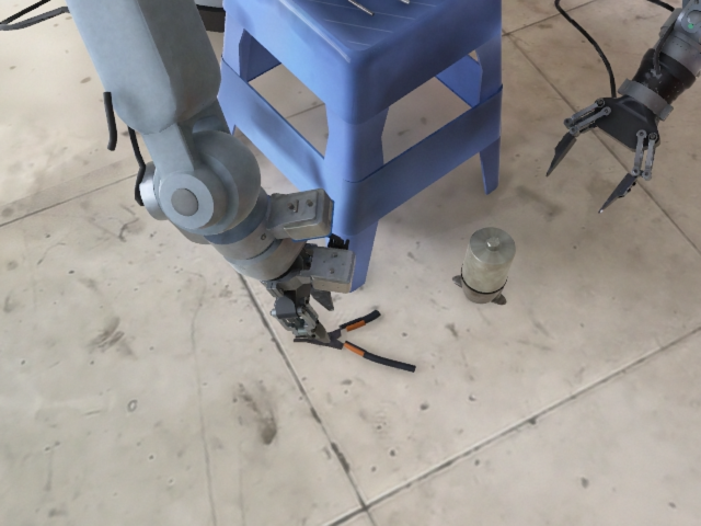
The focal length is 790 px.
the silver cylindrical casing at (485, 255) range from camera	957 mm
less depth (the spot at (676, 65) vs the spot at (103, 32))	the spot at (103, 32)
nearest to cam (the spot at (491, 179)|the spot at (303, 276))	the spot at (303, 276)
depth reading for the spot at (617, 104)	980 mm
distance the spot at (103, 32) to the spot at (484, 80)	480 mm
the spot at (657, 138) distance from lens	958 mm
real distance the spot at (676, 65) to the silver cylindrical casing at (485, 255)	318 mm
